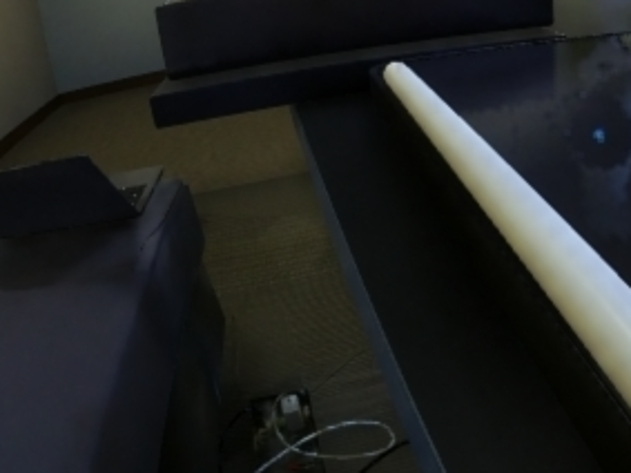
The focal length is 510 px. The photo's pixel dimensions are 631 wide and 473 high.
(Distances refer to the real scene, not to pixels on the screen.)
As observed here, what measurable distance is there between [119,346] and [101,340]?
27 millimetres

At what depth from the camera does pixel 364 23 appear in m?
0.218

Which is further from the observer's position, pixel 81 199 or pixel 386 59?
pixel 81 199

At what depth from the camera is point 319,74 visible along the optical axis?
207 millimetres

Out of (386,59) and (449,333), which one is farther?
(386,59)

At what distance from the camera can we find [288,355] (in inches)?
44.30

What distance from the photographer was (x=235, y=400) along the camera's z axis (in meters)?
1.034

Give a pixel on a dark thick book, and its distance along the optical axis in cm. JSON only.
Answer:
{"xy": [317, 1], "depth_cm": 21.2}

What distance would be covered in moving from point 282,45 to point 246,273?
4.067ft

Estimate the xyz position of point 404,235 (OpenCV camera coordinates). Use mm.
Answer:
(20, 0, 113)

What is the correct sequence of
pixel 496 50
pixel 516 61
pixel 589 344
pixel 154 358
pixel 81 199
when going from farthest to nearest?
pixel 81 199
pixel 154 358
pixel 496 50
pixel 516 61
pixel 589 344

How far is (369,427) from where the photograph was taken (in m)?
0.918

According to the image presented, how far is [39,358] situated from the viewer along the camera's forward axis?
0.545 meters

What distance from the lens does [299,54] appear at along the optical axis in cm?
22.4

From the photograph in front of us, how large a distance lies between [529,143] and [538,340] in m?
0.061

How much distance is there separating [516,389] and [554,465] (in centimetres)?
1.5

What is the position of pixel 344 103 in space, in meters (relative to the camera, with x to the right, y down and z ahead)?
(0.012, -0.054, 0.206)

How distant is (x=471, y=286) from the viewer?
94 millimetres

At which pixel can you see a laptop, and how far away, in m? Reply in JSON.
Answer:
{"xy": [39, 197], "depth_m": 0.718}
